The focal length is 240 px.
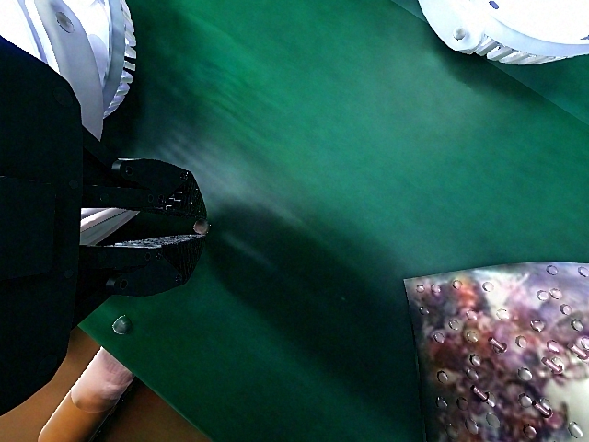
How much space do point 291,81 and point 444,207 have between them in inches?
6.47

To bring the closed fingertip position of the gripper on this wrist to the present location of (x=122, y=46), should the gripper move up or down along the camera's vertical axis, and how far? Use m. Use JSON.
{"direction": "up", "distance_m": 0.121}

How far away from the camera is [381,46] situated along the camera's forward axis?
0.198m

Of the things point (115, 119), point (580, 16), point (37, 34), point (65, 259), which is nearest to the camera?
point (65, 259)

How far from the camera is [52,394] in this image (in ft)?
1.255

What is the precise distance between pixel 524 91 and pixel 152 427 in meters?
0.611

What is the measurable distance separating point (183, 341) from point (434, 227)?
232 mm

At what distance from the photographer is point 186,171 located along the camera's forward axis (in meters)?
0.145

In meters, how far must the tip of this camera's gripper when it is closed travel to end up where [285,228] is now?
0.069

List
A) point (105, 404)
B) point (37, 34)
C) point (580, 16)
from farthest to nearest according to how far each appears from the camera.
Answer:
point (105, 404) → point (580, 16) → point (37, 34)

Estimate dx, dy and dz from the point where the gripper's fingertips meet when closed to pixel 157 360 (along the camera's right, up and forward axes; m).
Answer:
(-0.043, -0.117, 0.015)

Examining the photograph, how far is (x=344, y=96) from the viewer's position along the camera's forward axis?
200 mm

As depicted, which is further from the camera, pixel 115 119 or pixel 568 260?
pixel 115 119

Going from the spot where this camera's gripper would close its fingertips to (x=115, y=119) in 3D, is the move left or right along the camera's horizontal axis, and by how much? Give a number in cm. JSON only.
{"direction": "left", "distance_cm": 8.6}

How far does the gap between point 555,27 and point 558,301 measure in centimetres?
18.7

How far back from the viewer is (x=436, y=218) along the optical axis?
19.2 cm

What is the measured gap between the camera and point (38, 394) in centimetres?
38.5

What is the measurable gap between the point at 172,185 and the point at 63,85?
2.87 inches

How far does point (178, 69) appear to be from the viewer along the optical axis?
212mm

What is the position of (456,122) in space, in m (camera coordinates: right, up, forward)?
(0.130, 0.079, 0.192)

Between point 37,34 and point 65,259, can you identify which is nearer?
point 65,259

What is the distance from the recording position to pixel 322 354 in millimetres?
197

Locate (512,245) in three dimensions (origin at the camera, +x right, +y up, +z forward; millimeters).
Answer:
(171, -19, 187)

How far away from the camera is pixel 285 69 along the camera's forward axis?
0.671 ft

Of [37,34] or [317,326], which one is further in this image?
[317,326]

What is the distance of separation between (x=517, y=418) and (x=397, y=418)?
8.1 cm

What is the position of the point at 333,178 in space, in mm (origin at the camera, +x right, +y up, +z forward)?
(33, 36, 199)
